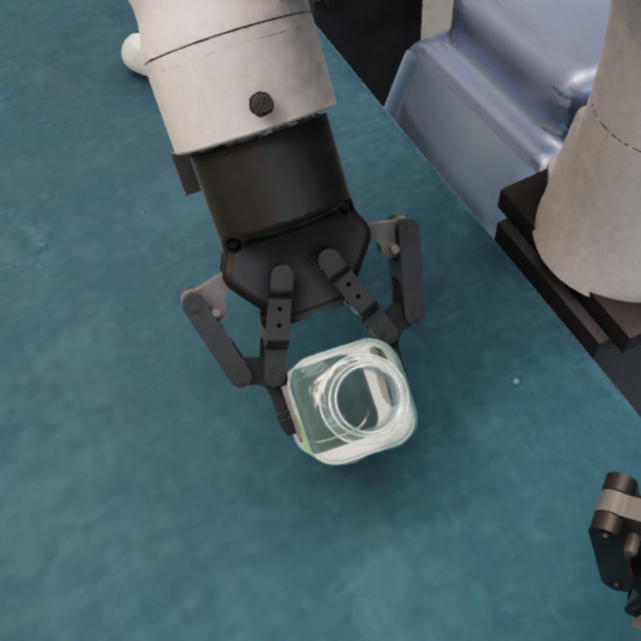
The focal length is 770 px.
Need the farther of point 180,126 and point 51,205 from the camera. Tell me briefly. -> Point 51,205, I'd say.
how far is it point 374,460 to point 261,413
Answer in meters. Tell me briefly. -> Around 0.092 m, point to point.
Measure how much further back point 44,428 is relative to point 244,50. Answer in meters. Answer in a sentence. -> That's about 0.237 m.
